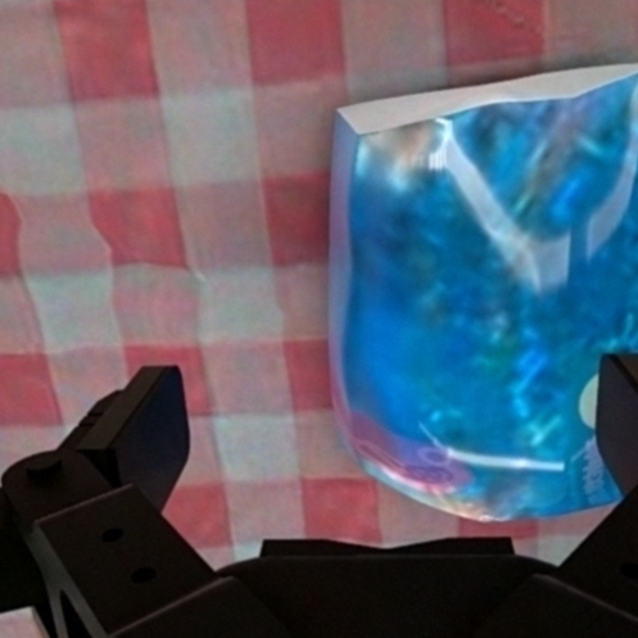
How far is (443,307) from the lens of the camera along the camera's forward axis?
199 mm

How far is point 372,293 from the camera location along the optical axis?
0.216 m

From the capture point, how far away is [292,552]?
0.088 meters

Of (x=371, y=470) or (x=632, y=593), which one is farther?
(x=371, y=470)

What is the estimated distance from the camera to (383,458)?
0.786 ft

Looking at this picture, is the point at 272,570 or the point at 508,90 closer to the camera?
the point at 272,570

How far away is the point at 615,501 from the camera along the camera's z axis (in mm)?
222

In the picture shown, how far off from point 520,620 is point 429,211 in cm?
13.9

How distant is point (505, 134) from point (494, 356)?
2.35 inches

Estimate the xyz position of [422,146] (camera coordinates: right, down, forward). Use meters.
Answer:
(0.027, -0.044, 0.184)

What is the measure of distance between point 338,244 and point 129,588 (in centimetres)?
17.1

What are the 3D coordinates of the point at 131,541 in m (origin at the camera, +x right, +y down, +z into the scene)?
(-0.021, 0.025, 0.081)

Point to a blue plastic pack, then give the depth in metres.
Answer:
(494, 322), 0.195 metres

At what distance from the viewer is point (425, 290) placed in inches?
7.89

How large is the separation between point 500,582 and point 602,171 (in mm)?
134

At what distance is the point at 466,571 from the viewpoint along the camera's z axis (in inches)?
3.20

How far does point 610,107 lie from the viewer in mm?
179

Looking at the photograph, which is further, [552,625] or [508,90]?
[508,90]
